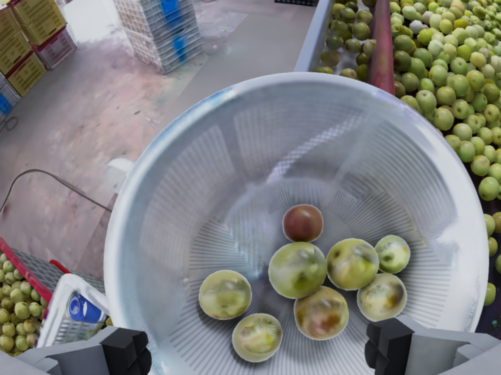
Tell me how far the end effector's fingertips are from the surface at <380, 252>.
152 millimeters
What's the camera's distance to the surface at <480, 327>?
236 millimeters
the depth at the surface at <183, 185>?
181 millimeters
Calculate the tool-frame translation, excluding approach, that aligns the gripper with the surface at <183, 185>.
52 millimeters to the left, 68 millimeters up
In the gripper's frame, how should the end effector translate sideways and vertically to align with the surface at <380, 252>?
101 millimeters to the right, 13 millimeters up
